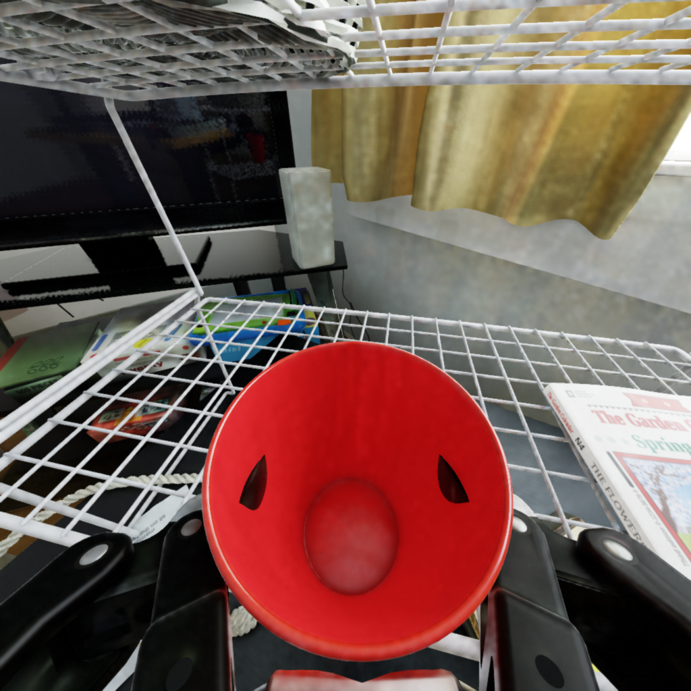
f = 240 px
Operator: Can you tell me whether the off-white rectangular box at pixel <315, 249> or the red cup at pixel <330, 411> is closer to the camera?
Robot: The red cup
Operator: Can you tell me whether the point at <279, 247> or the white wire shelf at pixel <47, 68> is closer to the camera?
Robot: The white wire shelf at pixel <47, 68>
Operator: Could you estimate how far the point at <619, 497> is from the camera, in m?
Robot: ~0.136 metres
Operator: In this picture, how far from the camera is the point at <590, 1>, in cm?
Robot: ~7.6 centimetres
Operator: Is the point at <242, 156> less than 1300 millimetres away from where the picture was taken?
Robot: Yes
